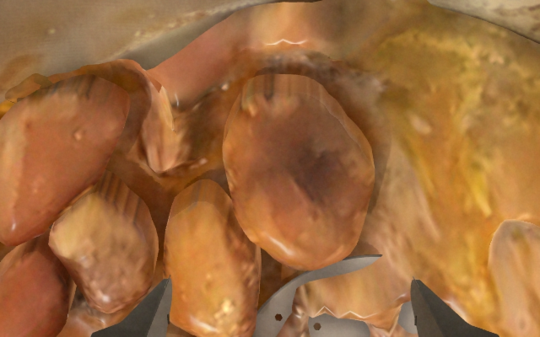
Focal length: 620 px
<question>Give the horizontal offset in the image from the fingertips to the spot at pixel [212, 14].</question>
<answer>Looks like 28 millimetres to the left.</answer>
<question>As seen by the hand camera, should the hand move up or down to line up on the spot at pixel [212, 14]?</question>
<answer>Up, in the camera frame.</answer>
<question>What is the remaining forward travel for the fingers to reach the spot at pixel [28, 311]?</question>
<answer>The spot at pixel [28, 311]: 26 millimetres.</answer>
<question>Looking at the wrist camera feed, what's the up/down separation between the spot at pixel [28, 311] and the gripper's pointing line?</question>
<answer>Offset is 29 millimetres down.</answer>
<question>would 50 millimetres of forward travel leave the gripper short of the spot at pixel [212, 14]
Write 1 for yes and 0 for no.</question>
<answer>1</answer>
